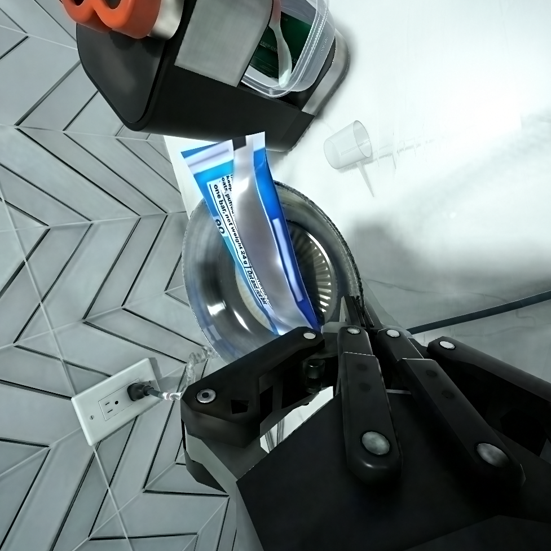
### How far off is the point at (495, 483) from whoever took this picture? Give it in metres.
0.061 metres.

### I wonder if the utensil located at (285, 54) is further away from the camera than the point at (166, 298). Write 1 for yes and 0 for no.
0

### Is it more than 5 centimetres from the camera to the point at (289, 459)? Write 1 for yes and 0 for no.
1

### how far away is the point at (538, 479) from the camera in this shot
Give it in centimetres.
6.8 centimetres.

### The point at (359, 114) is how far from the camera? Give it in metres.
0.398 metres.

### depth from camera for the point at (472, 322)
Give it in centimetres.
38.5 centimetres.

